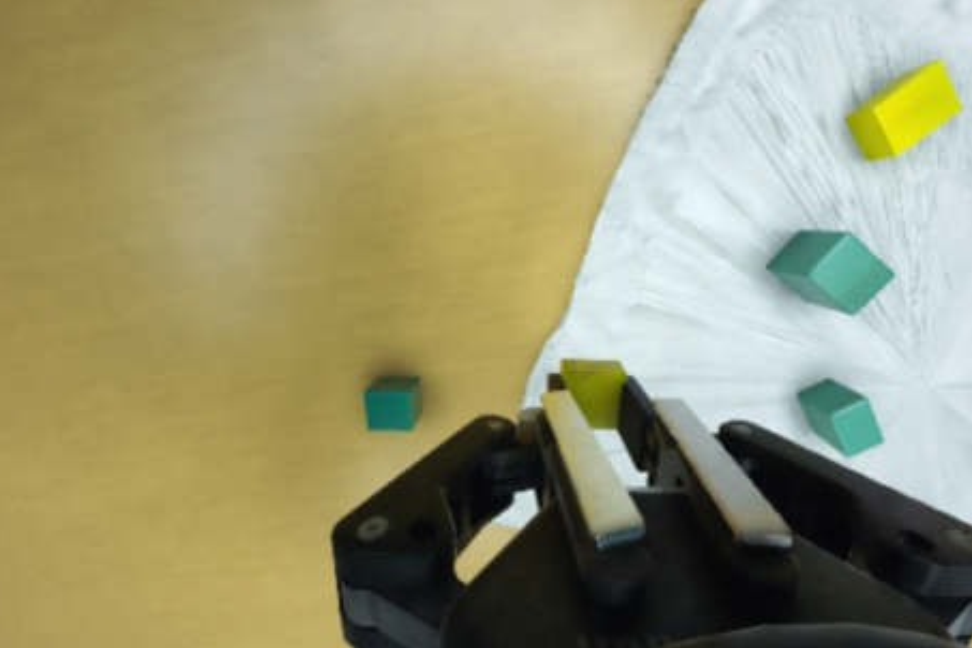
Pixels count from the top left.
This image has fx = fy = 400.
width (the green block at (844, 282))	53 mm
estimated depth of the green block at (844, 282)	208 mm
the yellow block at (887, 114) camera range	203 mm
